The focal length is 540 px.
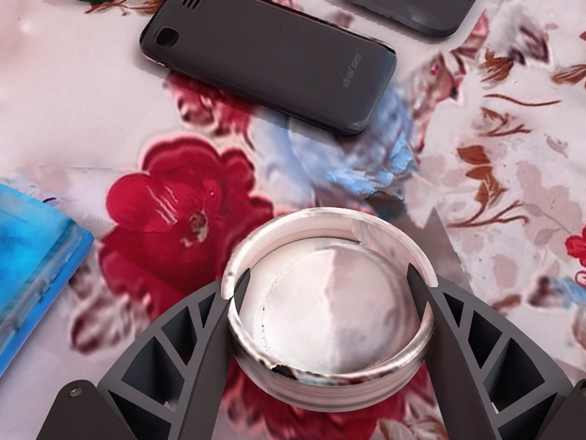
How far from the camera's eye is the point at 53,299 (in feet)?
0.668

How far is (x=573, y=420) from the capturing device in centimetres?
10.2

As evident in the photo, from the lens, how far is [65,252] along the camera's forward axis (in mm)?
196

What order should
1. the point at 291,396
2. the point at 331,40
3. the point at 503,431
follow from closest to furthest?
the point at 503,431
the point at 291,396
the point at 331,40

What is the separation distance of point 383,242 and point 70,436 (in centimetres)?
10.5

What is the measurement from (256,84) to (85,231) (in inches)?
3.57

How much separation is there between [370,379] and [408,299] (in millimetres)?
37

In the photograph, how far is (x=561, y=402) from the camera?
11.5 centimetres

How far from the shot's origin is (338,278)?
0.554 ft

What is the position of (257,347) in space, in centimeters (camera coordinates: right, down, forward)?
(-0.9, 3.3, 14.0)

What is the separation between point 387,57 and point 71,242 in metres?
0.148

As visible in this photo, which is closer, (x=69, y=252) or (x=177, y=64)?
(x=69, y=252)

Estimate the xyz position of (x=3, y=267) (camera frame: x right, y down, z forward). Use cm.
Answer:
(-9.6, 1.6, 18.2)

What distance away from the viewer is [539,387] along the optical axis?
0.388 ft

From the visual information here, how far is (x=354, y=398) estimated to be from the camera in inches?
5.45

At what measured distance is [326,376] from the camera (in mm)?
134

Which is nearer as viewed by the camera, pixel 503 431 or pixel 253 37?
pixel 503 431
